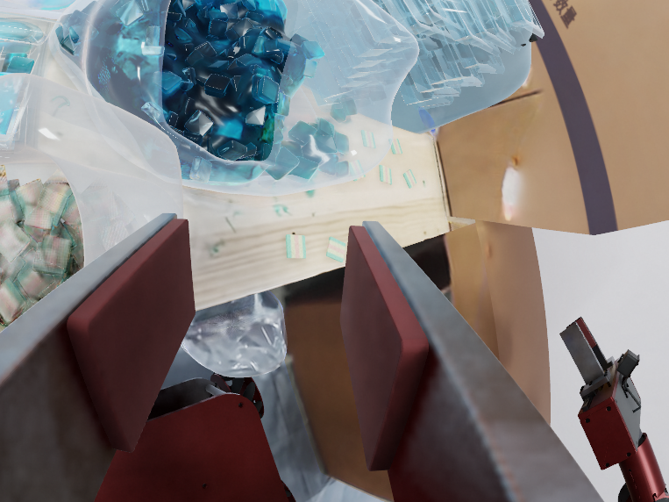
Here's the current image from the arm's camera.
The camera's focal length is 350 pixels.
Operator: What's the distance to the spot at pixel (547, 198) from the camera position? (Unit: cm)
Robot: 43.8 centimeters
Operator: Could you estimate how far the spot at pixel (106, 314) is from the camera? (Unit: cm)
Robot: 3.5 centimeters
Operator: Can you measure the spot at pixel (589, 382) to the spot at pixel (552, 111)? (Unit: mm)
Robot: 372 millimeters
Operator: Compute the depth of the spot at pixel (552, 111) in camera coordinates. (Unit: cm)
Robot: 42.9 centimeters
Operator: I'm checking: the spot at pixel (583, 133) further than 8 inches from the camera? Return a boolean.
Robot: true
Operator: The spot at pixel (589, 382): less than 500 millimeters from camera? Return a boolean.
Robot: true
